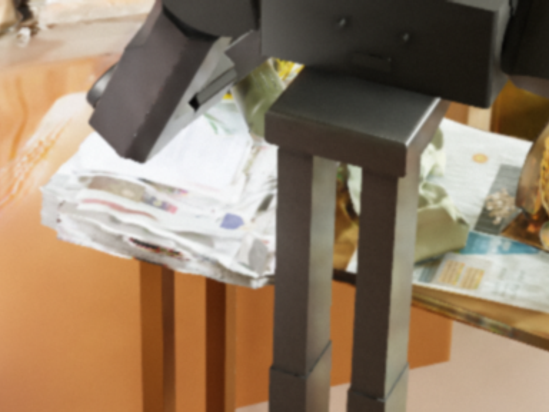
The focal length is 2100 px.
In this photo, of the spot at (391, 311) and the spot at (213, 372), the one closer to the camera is the spot at (391, 311).
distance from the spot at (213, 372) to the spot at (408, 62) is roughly 1.41 metres
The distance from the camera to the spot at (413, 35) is 2.15 metres.
